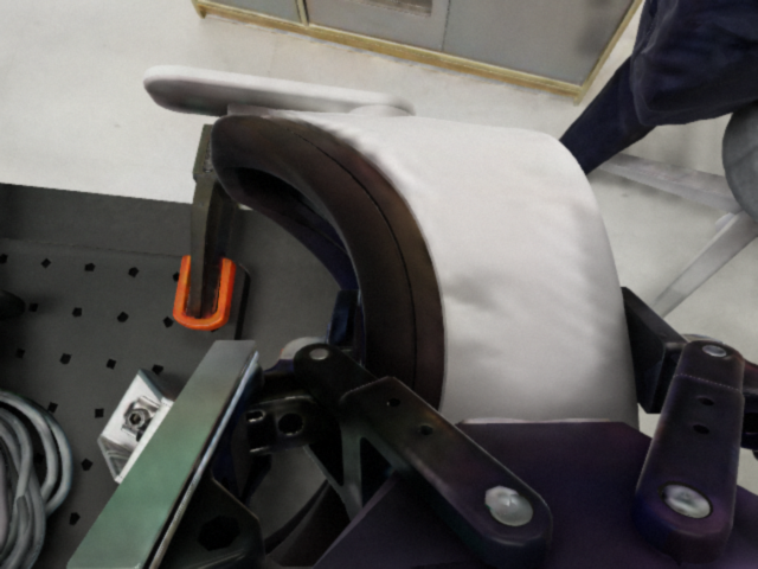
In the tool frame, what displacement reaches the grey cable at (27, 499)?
left 7.9 inches, down 4.5 inches, forward 0.8 inches
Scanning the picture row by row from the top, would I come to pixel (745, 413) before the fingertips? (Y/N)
N
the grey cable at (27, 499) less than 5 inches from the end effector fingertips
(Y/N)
N
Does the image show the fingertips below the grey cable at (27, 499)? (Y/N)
N
